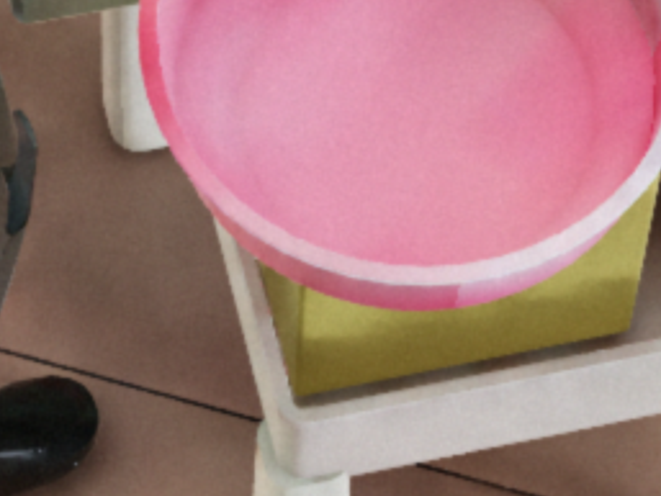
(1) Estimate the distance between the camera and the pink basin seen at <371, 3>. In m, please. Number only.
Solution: 2.31
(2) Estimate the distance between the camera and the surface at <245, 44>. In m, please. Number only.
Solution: 2.29
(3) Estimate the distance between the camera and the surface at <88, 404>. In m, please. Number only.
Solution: 2.78
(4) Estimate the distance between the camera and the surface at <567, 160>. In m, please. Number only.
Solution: 2.27
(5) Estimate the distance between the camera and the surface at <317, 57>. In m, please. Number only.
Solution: 2.29
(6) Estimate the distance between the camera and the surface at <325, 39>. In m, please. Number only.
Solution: 2.30
